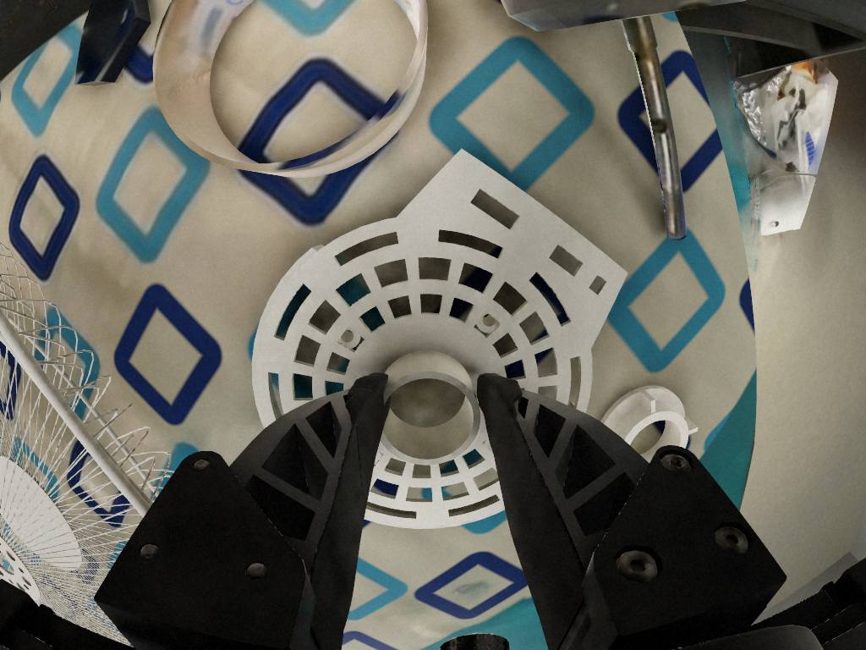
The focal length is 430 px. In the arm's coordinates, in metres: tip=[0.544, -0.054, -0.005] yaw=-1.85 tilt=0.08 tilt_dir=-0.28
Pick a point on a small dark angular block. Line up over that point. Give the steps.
Small dark angular block: pixel (102, 49)
Where the gripper would land: (424, 361)
Error right in the image ≈ -0.122 m
Error up in the image ≈ 0.128 m
Image right, in the arm's axes = (cos(yaw), sin(yaw)) = (cos(-1.85), sin(-1.85)) = (-0.276, -0.961)
Image up, in the arm's axes = (-sin(yaw), cos(yaw)) = (0.961, -0.276)
Move = error right × image right + error up × image up = -0.122 × (-0.276, -0.961) + 0.128 × (0.961, -0.276) = (0.157, 0.082) m
Target = tip + move = (0.544, -0.054) + (0.157, 0.082) = (0.701, 0.028) m
Distance to move = √(0.157² + 0.082²) = 0.177 m
Lined up before the move (within 0.02 m)? 0.177 ≥ 0.02, so no
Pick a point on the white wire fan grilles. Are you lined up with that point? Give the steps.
White wire fan grilles: pixel (17, 496)
Where the gripper would land: (424, 361)
Error right in the image ≈ -0.277 m
Error up in the image ≈ -0.101 m
Image right, in the arm's axes = (cos(yaw), sin(yaw)) = (cos(-1.85), sin(-1.85)) = (-0.276, -0.961)
Image up, in the arm's axes = (-sin(yaw), cos(yaw)) = (0.961, -0.276)
Move = error right × image right + error up × image up = -0.277 × (-0.276, -0.961) + (-0.101) × (0.961, -0.276) = (-0.021, 0.294) m
Target = tip + move = (0.544, -0.054) + (-0.021, 0.294) = (0.523, 0.240) m
Distance to move = √((-0.021)² + 0.294²) = 0.295 m
Lined up (within 0.02 m)? 0.295 ≥ 0.02, so no
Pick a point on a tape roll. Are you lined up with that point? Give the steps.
Tape roll: pixel (193, 35)
Where the gripper would land: (424, 361)
Error right in the image ≈ -0.074 m
Error up in the image ≈ 0.118 m
Image right, in the arm's axes = (cos(yaw), sin(yaw)) = (cos(-1.85), sin(-1.85)) = (-0.276, -0.961)
Image up, in the arm's axes = (-sin(yaw), cos(yaw)) = (0.961, -0.276)
Move = error right × image right + error up × image up = -0.074 × (-0.276, -0.961) + 0.118 × (0.961, -0.276) = (0.134, 0.039) m
Target = tip + move = (0.544, -0.054) + (0.134, 0.039) = (0.678, -0.015) m
Distance to move = √(0.134² + 0.039²) = 0.140 m
Lined up (within 0.02 m)? 0.140 ≥ 0.02, so no
